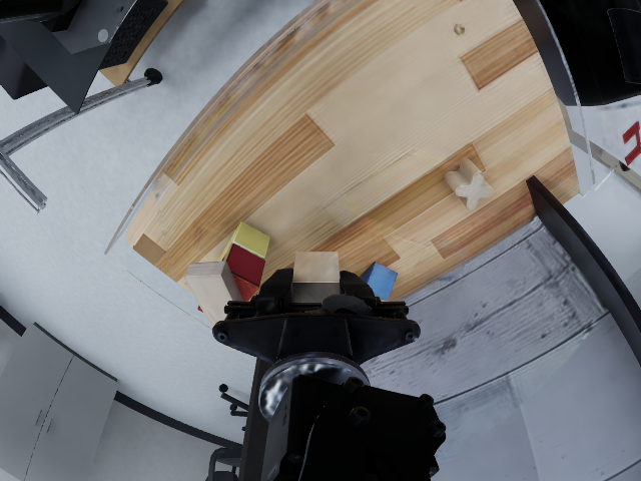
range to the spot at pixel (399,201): 0.228 meters
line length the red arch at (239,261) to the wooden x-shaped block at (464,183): 0.172 meters
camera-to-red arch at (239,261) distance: 0.210 meters
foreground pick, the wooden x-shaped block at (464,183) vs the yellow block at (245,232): the wooden x-shaped block
